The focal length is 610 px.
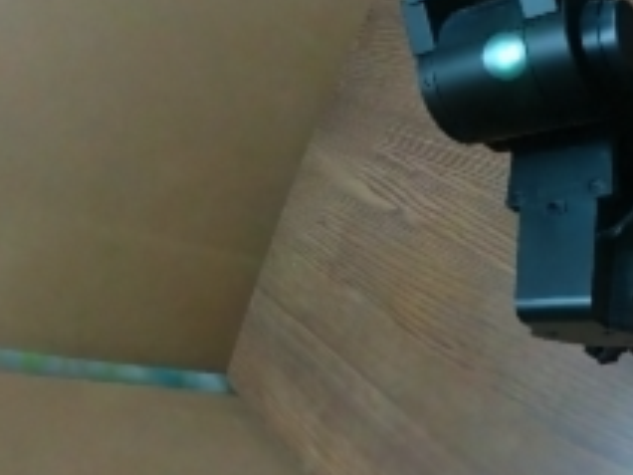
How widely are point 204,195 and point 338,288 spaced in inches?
10.09

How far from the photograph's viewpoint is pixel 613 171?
216 mm

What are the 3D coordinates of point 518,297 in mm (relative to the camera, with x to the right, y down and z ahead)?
(81, 24, 236)

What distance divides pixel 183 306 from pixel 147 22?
43.2 cm

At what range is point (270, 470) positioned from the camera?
0.79 meters

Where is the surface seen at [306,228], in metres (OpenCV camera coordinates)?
(-0.016, -0.014, 0.935)

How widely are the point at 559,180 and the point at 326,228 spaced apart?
66.3 centimetres

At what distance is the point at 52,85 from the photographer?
75.5 centimetres

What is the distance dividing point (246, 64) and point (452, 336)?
0.51 metres

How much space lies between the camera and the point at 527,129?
222 millimetres

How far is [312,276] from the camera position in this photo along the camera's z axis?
0.89 m

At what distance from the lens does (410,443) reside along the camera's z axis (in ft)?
2.20

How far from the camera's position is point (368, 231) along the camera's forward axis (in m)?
0.81

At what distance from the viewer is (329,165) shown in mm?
924

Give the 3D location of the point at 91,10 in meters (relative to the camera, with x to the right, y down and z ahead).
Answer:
(-0.309, -0.303, 0.750)

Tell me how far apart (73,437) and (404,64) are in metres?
0.66

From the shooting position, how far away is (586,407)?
0.51m
